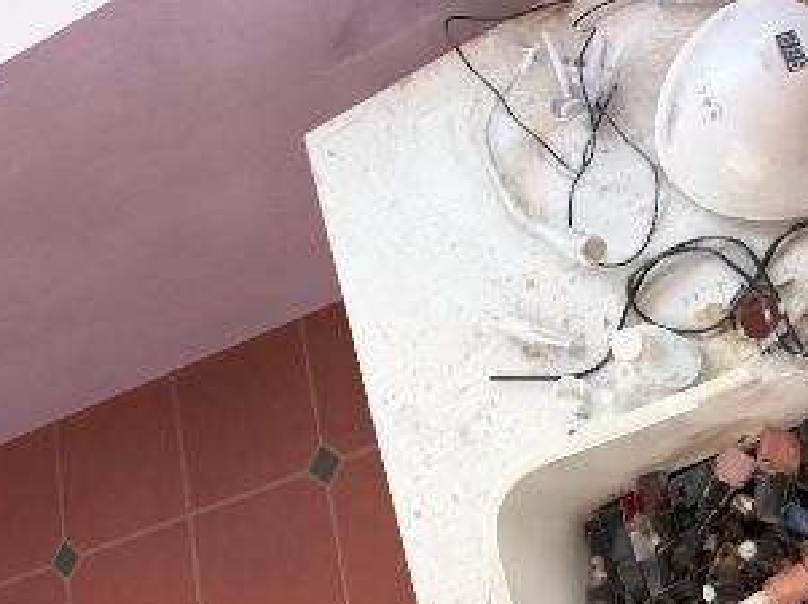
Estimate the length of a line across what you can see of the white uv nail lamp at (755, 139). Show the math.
Real span ≈ 18.9 cm
Endpoints: (734, 2), (769, 225)
Apparent span = √((769 − 734)² + (225 − 2)²) = 226 px
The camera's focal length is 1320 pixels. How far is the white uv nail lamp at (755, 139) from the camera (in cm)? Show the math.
Distance from the camera = focal length × real span ÷ apparent span = 1320 × 18.9 ÷ 226 = 110.4 cm
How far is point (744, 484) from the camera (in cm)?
105.8
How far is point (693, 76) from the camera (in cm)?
109.2
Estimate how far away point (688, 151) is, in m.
1.10
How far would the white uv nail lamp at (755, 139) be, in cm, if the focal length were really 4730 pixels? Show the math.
Distance from the camera = focal length × real span ÷ apparent span = 4730 × 18.9 ÷ 226 = 395.6 cm
